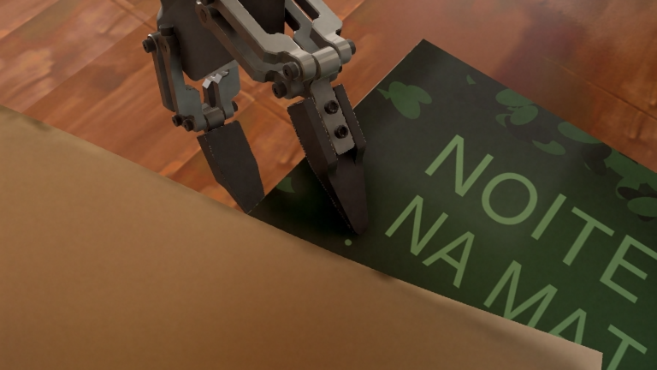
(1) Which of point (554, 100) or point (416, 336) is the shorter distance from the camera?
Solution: point (416, 336)
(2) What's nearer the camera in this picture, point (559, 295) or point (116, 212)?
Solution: point (116, 212)
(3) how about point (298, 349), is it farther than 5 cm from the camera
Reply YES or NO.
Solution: YES
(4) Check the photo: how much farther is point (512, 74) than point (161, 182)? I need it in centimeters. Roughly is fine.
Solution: 119 cm
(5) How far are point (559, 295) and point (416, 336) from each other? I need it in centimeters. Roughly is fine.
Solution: 14 cm
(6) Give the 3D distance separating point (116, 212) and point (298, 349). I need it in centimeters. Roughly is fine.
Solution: 5 cm
